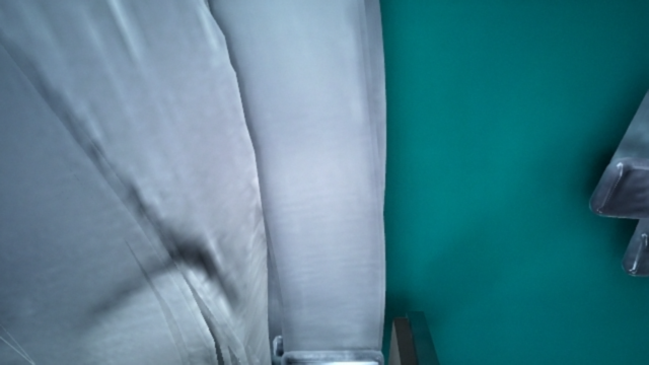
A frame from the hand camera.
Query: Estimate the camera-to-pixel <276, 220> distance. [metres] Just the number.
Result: 0.09
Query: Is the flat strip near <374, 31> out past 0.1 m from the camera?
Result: No.
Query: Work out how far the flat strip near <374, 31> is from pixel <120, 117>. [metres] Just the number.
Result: 0.04
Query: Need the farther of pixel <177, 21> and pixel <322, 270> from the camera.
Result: pixel <322, 270>
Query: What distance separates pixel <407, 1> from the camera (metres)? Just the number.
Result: 0.08
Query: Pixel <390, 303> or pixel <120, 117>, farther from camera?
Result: pixel <390, 303>
